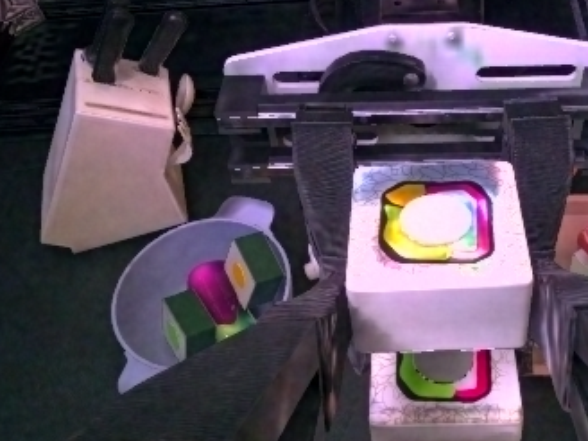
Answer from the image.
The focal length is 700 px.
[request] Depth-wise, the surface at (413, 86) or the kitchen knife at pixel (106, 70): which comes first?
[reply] the surface at (413, 86)
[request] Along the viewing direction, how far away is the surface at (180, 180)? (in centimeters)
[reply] 60.3 centimeters
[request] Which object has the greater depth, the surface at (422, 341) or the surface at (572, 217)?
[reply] the surface at (572, 217)
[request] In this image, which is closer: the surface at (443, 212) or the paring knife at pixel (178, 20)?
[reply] the surface at (443, 212)
